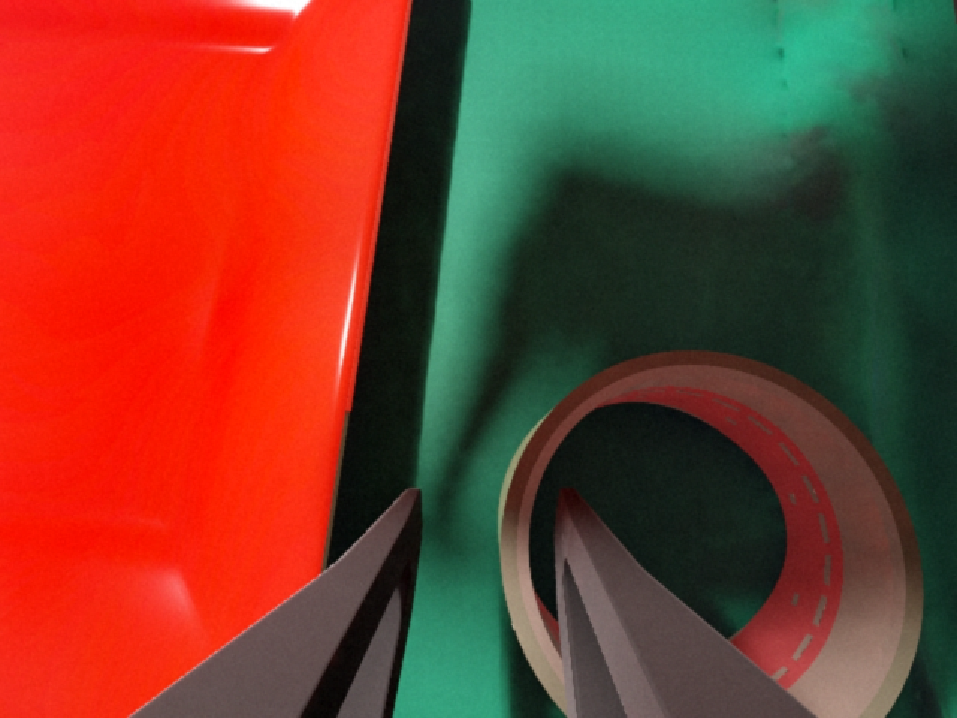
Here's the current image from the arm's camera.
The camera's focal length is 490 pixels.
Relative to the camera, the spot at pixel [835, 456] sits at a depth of eleven centimetres.
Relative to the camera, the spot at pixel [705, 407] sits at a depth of fourteen centimetres.
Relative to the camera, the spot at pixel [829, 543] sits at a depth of twelve centimetres.
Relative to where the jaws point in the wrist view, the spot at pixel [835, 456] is one centimetre up.
